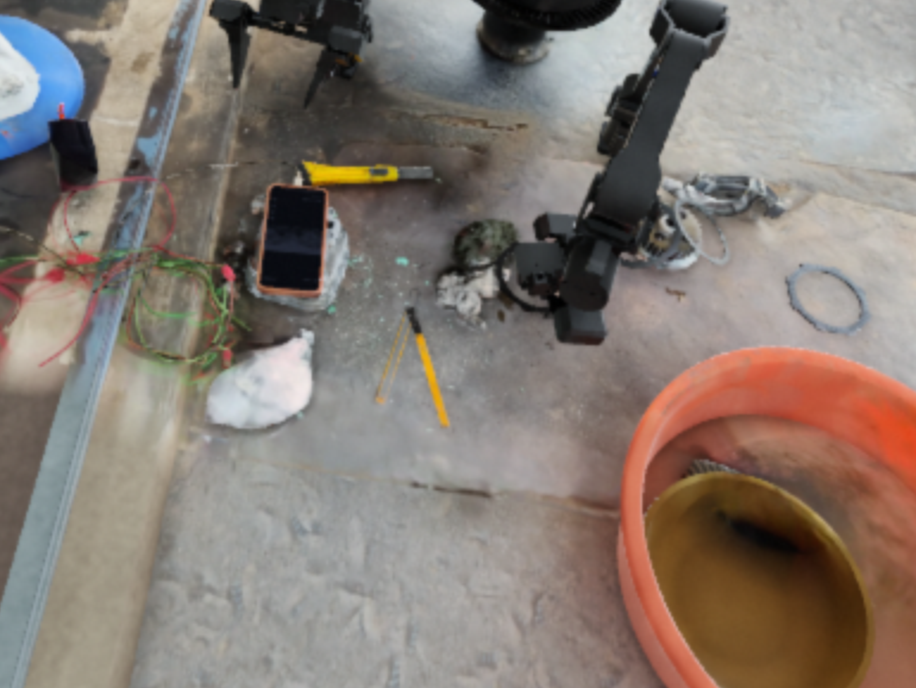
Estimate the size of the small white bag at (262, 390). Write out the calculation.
Real size ≈ 15.0 cm
Edges: (207, 421), (311, 364)
Size in the image = √((311 - 207)² + (421 - 364)²) = 119 px
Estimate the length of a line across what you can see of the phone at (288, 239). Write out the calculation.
Real size ≈ 8.1 cm
Edges: (261, 238), (325, 242)
Size in the image = √((325 - 261)² + (242 - 238)²) = 64 px
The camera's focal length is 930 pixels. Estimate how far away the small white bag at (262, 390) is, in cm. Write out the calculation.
Depth = focal length · real size / size in the image = 930 · 15.0 / 119 = 117.2 cm
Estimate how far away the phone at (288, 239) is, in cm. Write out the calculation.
Depth = focal length · real size / size in the image = 930 · 8.1 / 64 = 117.7 cm
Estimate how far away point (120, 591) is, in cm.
97.4
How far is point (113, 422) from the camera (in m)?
1.084
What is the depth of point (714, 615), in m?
1.006
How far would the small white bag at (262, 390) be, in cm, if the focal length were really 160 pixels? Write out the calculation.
Depth = focal length · real size / size in the image = 160 · 15.0 / 119 = 20.2 cm
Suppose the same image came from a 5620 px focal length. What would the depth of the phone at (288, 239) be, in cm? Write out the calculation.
Depth = focal length · real size / size in the image = 5620 · 8.1 / 64 = 711.3 cm
